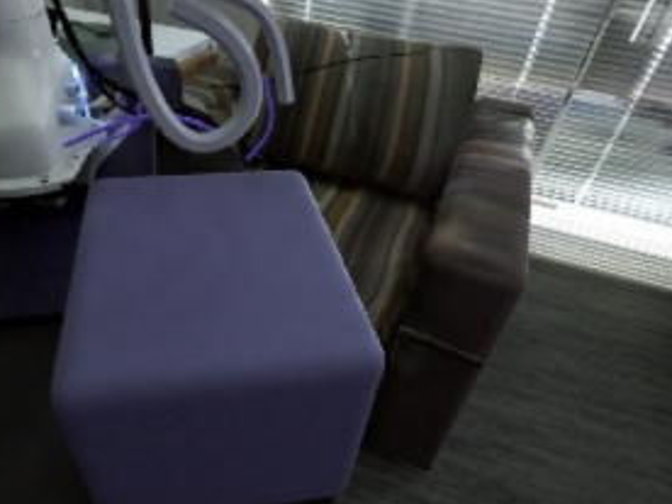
Question: What distance separates the purple box at pixel (152, 410) from the camera? Measure in centimetres. Tell me briefly.
Answer: About 21.3 cm.

Question: The point at (463, 466) is how far from the camera? Measure in centimetres. Tell me briefly.
Answer: Approximately 118.1 cm.

Question: Can you tell me whether the point at (30, 417) or the point at (432, 288) is closer to the camera? Tell me briefly.
Answer: Closer: the point at (30, 417)

Question: How far into the scene is the point at (553, 441), counting from the camera? Measure in centimetres. Tell me briefly.
Answer: Somewhere near 127.8 cm.

Question: Measure how far the point at (463, 466) and the purple box at pixel (152, 410) are from each other. Measure in centimetres. Tell me briefly.
Answer: Best guess: 113.2 cm.

